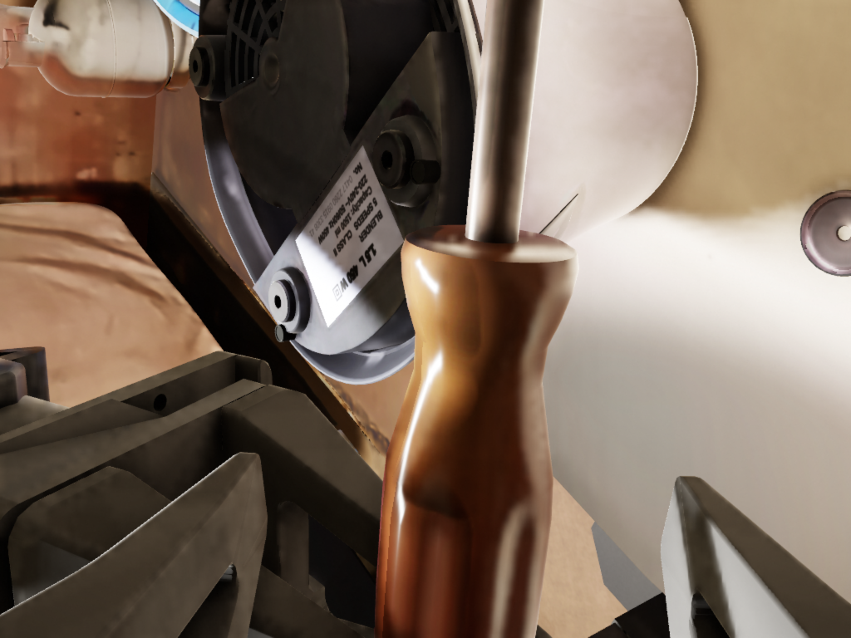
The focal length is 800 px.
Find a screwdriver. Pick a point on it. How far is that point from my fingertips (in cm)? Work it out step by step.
Where the fingertips would meet: pixel (463, 499), depth ≈ 11.1 cm
Screwdriver: pixel (442, 473), depth ≈ 11.1 cm
Forward = object depth − fingertip depth = 11.1 − 11.1 = 0.0 cm
Right of the fingertips ≈ -0.3 cm
Down from the fingertips ≈ -0.3 cm
Straight-line distance = √(forward² + right² + down²) = √(0.0² + (-0.3)² + (-0.3)²) = 0.4 cm
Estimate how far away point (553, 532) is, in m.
1.667
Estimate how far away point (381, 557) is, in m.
0.120
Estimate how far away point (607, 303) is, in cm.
37.8
